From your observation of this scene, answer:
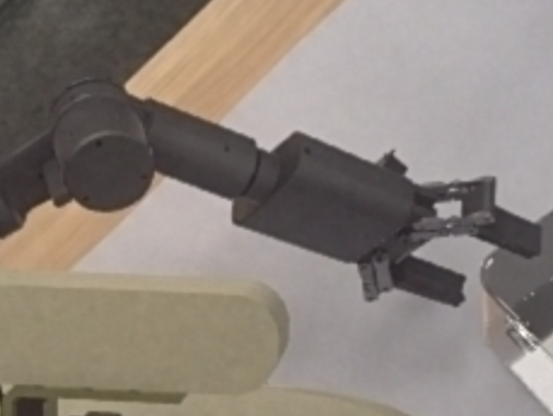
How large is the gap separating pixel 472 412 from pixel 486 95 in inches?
11.26

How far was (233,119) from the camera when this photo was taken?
180.7 cm

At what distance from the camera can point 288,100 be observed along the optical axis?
5.949 feet

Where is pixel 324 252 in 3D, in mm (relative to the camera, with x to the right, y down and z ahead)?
(35, 32, 1571)

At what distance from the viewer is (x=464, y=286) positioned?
1712 mm

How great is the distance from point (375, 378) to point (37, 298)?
79.8cm

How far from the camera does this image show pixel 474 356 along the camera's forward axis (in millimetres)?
1680

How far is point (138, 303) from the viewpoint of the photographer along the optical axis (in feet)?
2.952

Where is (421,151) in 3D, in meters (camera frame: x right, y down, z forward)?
(0.117, -0.046, 1.779)

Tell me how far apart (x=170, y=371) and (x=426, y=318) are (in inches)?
32.07

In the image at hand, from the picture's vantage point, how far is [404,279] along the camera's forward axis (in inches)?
63.55

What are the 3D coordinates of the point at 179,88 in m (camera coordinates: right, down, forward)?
(-0.082, -0.102, 1.854)

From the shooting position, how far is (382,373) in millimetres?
1679

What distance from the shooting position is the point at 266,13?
6.191 ft

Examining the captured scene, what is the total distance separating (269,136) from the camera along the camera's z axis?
70.72 inches

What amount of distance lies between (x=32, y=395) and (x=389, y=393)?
789 millimetres
